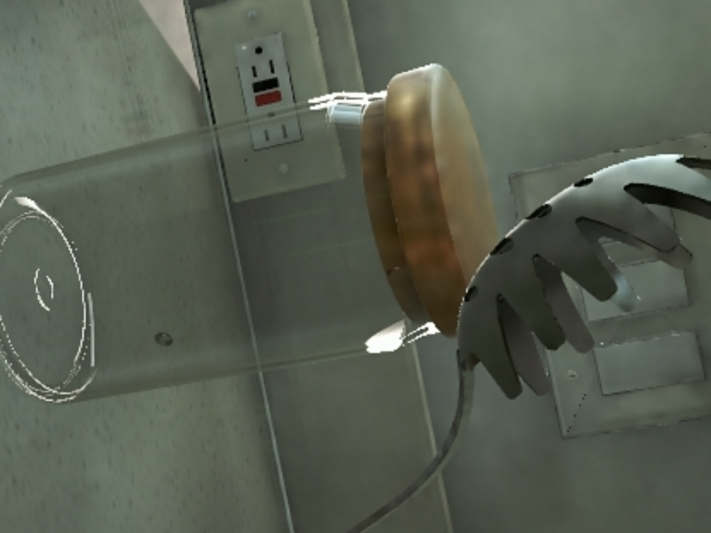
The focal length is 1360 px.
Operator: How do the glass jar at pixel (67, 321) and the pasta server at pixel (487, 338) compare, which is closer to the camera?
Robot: The pasta server sits closer.
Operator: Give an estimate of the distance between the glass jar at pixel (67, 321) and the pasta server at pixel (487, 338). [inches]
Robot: My estimate is 10.8 in.
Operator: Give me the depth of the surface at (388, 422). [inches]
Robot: I'd say 34.4 in.
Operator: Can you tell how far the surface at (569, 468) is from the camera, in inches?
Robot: Roughly 33.7 in from the viewpoint.
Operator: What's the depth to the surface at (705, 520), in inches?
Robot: It's 32.9 in away.
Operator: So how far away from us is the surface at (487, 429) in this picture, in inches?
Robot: 34.2 in.
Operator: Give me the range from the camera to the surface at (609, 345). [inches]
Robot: Roughly 33.1 in from the viewpoint.
